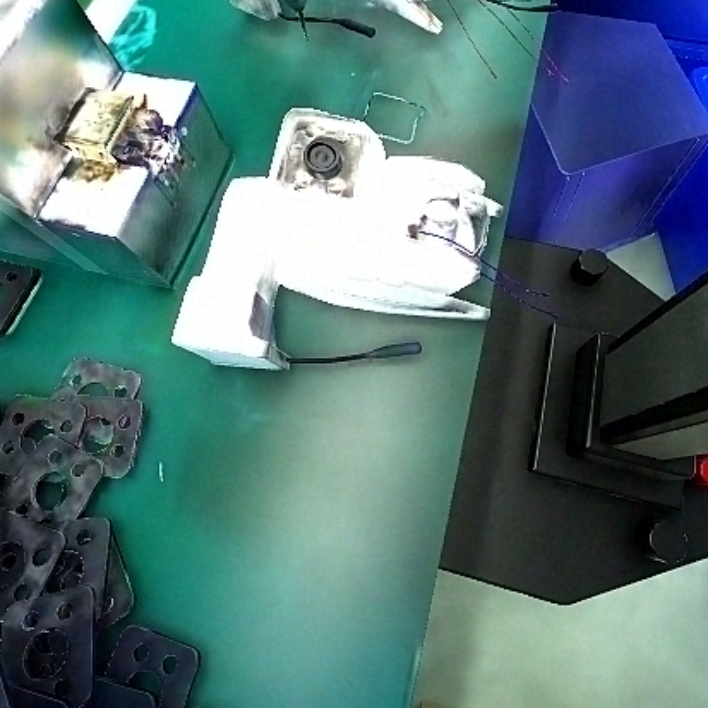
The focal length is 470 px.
Which one is farther, camera-wise: the spot at <309, 201> or the spot at <393, 348>? Reply in plain English.
Answer:
The spot at <393, 348>, by depth.
What depth would a depth sensor at the camera report for the spot at <390, 208>? Roughly is fine. Reply in plain English.
Answer:
0.28 m.
Compute the depth of the dark grey plate at <100, 408> in camera coordinates. Roughly is fine. Reply in plain English.
Answer:
0.34 m from the camera.
The spot at <283, 258> is how far from the camera? Roughly is fine. Reply in plain English.
Answer:
0.31 m or so.
Where along the depth axis is the spot at <448, 175>, counting from the camera? Roughly is fine. Reply in plain English.
Answer:
Depth: 0.31 m.
